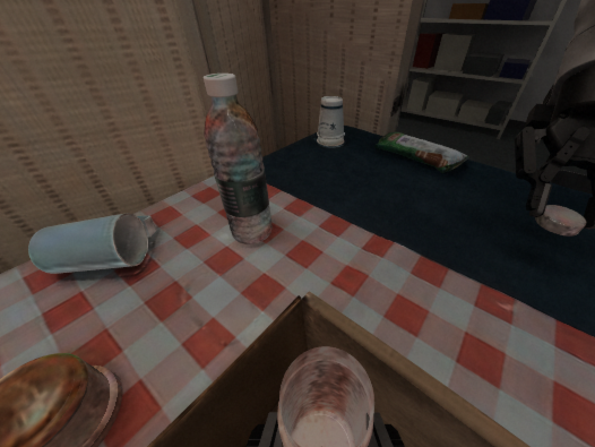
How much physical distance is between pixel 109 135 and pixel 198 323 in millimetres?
400

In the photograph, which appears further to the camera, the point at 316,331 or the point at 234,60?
the point at 234,60

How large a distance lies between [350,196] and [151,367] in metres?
0.38

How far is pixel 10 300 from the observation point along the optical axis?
0.34 meters

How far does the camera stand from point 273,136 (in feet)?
3.41

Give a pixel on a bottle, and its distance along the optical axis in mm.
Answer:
(238,199), 333 mm

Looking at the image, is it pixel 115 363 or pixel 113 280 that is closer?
pixel 115 363

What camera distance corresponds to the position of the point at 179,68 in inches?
18.60

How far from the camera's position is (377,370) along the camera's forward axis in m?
0.17

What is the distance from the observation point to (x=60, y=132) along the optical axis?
45.7 centimetres

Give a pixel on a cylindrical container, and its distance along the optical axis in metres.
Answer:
(305, 412), 0.187 metres

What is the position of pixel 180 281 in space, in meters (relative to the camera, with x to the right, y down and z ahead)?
(-0.150, 0.076, 0.347)

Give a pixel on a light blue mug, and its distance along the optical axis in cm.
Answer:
(62, 255), 32.9 cm

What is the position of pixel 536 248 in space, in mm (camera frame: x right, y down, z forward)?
(365, 37, 352)

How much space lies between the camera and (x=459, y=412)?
0.13 metres

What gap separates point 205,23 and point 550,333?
0.69 m

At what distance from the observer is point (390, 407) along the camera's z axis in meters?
0.18

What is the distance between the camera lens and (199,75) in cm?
48.9

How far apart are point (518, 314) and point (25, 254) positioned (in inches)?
32.79

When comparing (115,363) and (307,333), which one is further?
(115,363)

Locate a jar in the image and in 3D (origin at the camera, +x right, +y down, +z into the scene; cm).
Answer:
(94,431), at (-16.3, 17.0, 22.1)
